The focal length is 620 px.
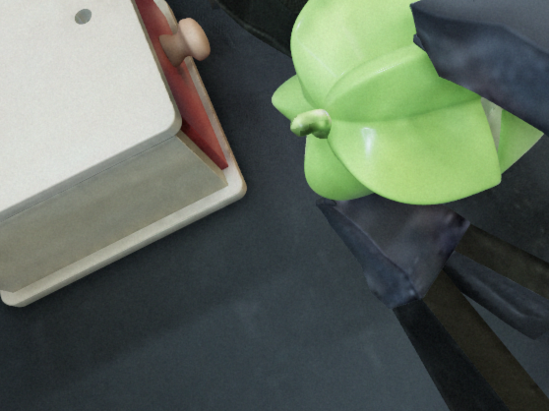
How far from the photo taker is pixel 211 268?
0.36m

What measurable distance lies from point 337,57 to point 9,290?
31.2 centimetres

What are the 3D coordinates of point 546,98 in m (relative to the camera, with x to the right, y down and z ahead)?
(0.037, -0.014, 0.079)

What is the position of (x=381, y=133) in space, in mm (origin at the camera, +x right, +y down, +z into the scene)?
(18, -12, 102)

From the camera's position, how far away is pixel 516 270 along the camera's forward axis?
0.14 m

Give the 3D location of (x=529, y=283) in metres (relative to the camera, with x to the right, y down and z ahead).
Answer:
(0.058, 0.018, 0.136)

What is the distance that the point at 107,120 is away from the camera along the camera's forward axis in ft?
0.88

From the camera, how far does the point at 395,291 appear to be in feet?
0.43

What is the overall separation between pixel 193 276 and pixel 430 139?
26.7 cm

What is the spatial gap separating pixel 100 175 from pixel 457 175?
0.700 feet

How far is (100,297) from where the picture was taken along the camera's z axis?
0.37m

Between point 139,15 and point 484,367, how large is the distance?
22.9cm

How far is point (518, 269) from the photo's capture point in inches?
5.40

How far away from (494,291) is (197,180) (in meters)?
0.21

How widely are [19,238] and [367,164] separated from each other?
9.94 inches

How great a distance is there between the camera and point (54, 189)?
0.27m

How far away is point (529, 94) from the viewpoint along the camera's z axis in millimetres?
80

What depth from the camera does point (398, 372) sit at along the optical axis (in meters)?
0.32
